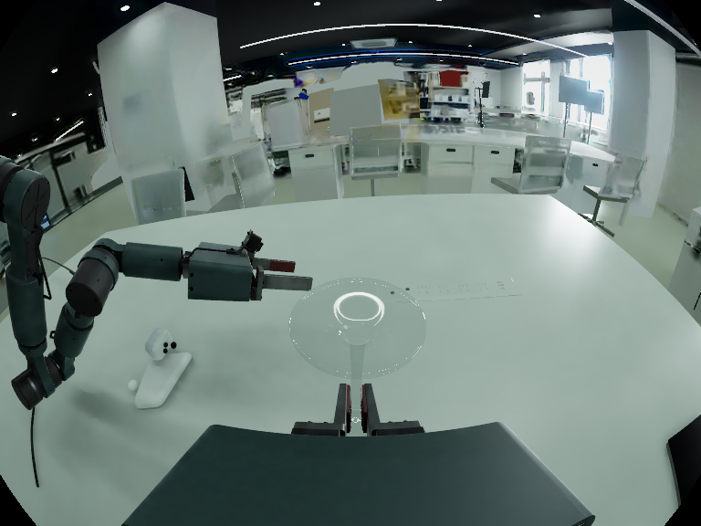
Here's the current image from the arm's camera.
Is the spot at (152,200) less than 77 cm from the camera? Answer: Nope
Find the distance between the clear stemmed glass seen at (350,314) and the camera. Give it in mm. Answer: 140 mm
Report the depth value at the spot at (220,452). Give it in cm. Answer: 8.9 cm
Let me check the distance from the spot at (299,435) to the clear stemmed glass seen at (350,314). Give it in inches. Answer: 2.5 in
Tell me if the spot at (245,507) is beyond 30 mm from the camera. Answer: Yep
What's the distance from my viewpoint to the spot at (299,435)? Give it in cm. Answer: 11.0 cm
